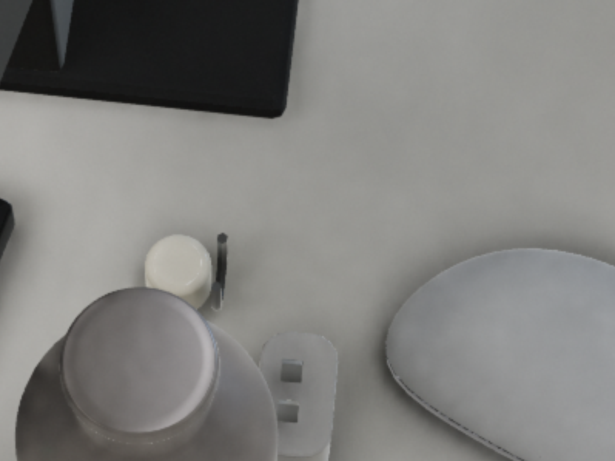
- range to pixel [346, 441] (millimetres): 751
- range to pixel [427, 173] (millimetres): 784
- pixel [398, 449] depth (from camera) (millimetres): 751
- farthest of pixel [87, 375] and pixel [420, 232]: pixel [420, 232]
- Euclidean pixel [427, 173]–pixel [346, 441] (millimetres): 91
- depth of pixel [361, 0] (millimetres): 806
